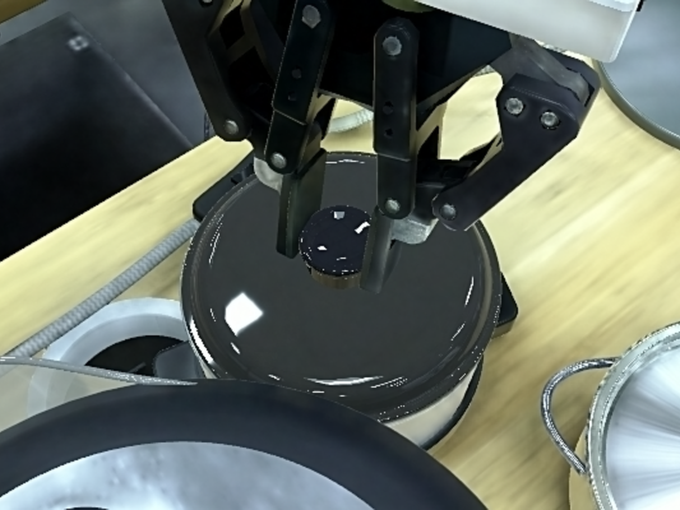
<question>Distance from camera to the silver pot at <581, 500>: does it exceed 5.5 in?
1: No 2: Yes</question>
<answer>2</answer>
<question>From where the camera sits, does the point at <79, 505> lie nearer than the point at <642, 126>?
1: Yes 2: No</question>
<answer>1</answer>
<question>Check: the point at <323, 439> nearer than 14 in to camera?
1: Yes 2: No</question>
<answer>1</answer>
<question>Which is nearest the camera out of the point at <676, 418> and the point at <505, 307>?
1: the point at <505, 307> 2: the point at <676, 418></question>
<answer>2</answer>
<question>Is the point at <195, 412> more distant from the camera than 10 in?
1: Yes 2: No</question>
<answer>2</answer>
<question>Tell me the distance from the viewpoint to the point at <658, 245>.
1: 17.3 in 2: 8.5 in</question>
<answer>1</answer>
